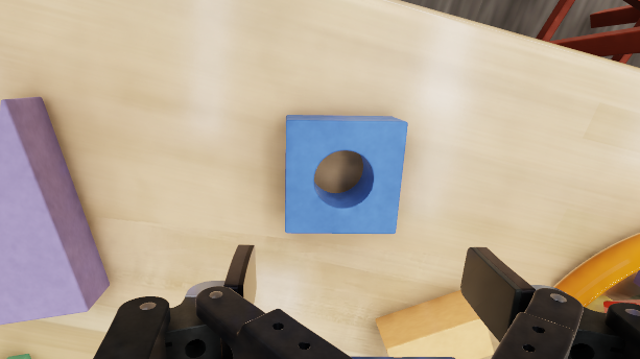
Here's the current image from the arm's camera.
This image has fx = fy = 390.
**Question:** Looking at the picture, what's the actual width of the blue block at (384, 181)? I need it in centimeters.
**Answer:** 7.4 centimeters

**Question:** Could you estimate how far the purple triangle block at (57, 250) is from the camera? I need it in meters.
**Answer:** 0.259 meters

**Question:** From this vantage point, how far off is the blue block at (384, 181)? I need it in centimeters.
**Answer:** 24.9 centimeters

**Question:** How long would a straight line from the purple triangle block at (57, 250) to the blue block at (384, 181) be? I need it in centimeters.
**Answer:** 22.0 centimeters

